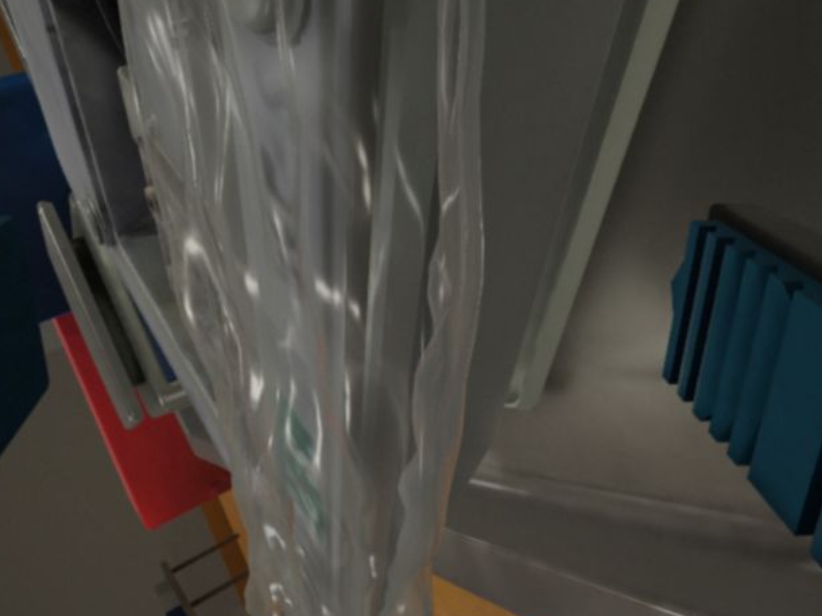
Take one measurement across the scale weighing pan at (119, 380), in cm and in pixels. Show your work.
Real span ≈ 22.3 cm
Opposite edges: (38, 202), (136, 426)
Span in pixels = √((136 − 38)² + (426 − 202)²) = 244 px
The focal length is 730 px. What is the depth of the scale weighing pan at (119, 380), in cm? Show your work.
Distance = focal length × real span / span in pixels = 730 × 22.3 / 244 = 66.7 cm
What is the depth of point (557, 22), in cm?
11.5
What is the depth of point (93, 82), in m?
0.28
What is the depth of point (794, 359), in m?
0.06
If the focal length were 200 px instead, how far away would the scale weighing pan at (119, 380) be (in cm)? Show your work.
Distance = focal length × real span / span in pixels = 200 × 22.3 / 244 = 18.3 cm
